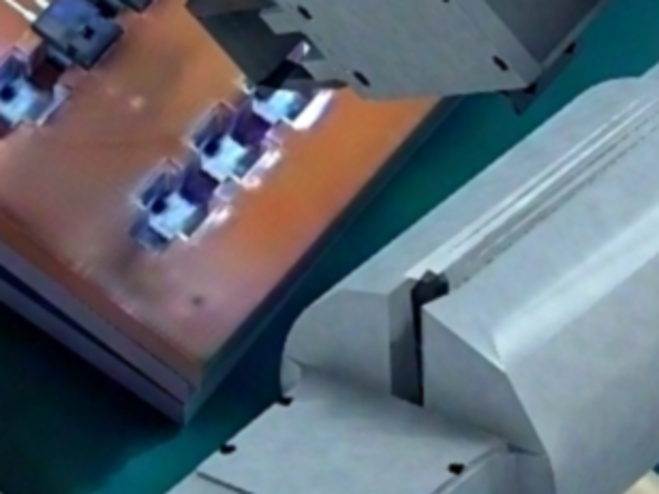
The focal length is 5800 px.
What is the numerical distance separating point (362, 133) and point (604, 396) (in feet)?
1.59

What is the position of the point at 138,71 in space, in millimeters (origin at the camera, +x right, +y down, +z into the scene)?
(-55, -50, 1655)

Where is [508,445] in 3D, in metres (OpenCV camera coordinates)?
(0.036, 0.040, 1.164)

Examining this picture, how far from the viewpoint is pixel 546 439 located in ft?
3.81

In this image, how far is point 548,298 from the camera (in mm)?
1172

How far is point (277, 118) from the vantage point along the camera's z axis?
166.5 centimetres

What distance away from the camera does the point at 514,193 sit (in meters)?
1.20

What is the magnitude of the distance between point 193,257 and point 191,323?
0.067 feet

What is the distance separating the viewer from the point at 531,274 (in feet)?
3.85

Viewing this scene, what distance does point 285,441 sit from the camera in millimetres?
1170

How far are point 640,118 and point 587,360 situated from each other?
0.220 feet

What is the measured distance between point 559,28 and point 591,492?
0.27 m

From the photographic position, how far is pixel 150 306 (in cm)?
162.4

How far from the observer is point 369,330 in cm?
117.7

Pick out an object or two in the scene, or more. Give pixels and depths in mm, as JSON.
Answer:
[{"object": "transistor", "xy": [65, 24], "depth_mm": 1657}]

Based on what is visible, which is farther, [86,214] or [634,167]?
[86,214]
